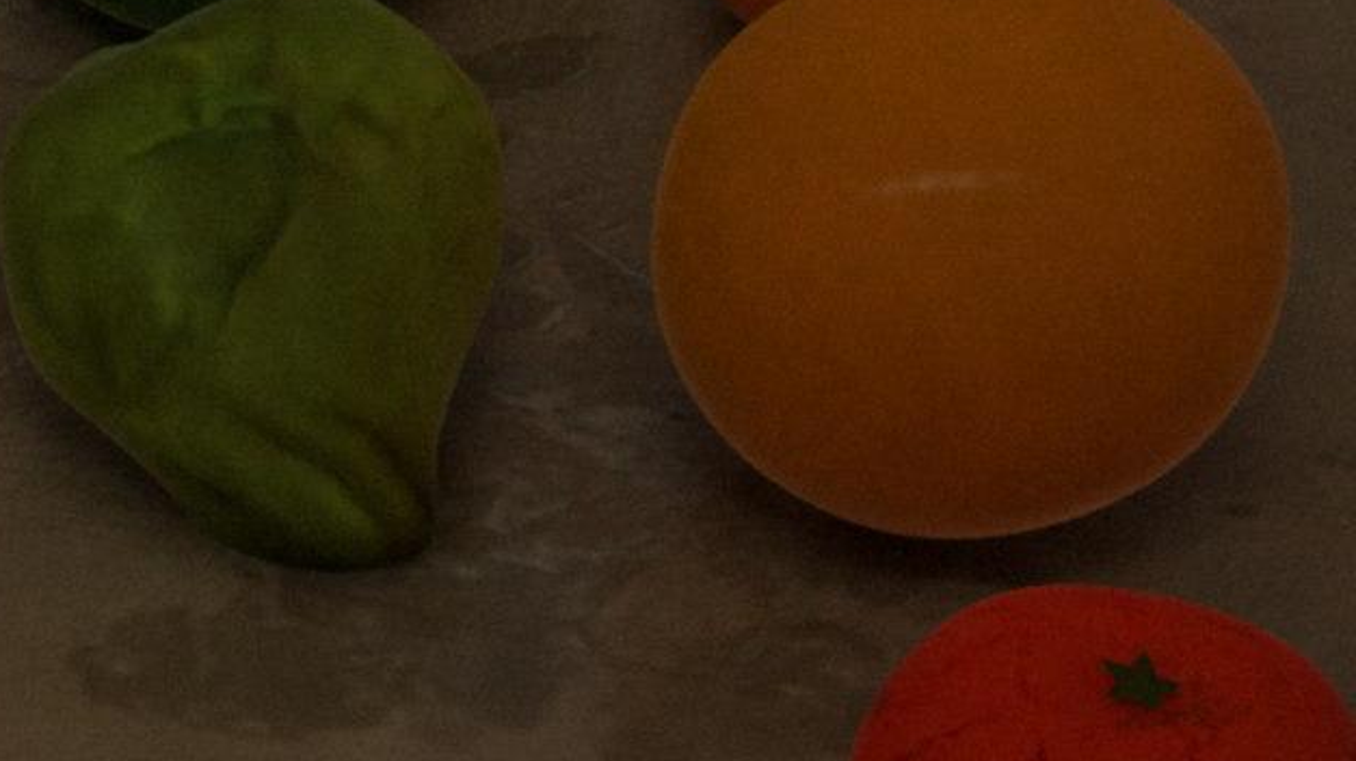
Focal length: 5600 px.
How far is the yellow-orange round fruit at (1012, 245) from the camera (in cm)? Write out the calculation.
Actual size ~ 7.8 cm
Edges: (655, 202), (1286, 278)
Size in pixels = sqrt((1286 - 655)**2 + (278 - 202)**2) = 636 px
Depth = focal length * actual size / size in pixels = 5600 * 7.8 / 636 = 68.7 cm
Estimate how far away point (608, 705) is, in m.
0.69
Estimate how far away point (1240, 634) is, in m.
0.62
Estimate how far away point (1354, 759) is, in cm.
61.2
